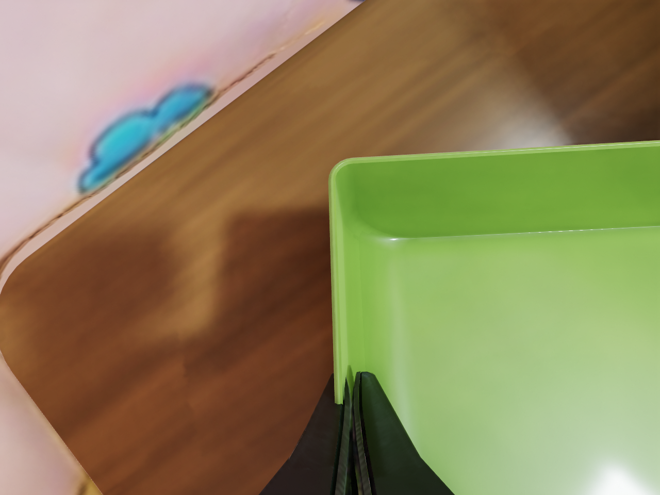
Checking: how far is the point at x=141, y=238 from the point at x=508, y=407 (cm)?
16.6 centimetres
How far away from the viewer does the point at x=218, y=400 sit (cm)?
19.7 centimetres
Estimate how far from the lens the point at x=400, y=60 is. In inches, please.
7.3 inches
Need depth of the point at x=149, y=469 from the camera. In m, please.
0.200 metres
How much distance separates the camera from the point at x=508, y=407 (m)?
0.115 metres
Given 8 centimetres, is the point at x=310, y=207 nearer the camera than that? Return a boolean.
false
